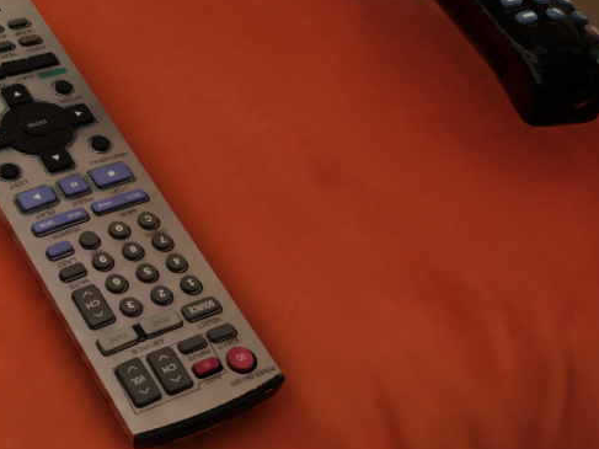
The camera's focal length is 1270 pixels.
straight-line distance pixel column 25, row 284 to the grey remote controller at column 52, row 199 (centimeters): 2.7
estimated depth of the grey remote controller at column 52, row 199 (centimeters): 39.4
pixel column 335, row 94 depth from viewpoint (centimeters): 49.1
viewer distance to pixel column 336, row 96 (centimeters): 49.0
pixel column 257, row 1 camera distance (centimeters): 51.5
